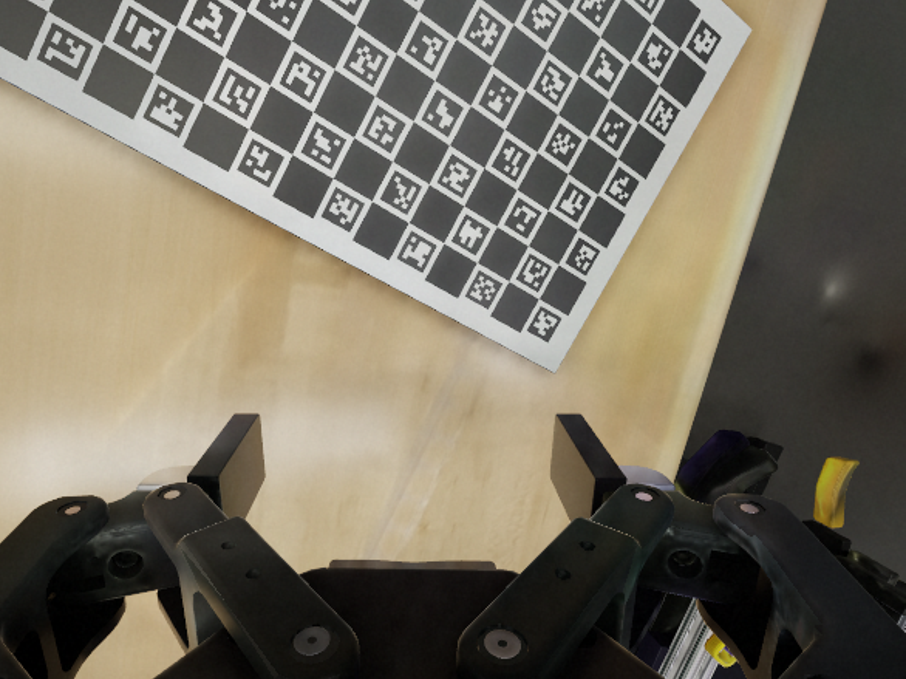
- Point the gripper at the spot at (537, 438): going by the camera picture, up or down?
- The answer is down.
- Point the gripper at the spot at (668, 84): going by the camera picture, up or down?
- The answer is up.
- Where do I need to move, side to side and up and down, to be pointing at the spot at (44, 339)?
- Shift it 16.0 cm left and 0.7 cm up.
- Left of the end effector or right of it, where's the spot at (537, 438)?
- Right for the spot at (537, 438).
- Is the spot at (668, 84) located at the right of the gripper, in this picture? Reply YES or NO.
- YES.
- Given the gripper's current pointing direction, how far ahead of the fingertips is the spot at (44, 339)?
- About 7.4 cm along the axis.
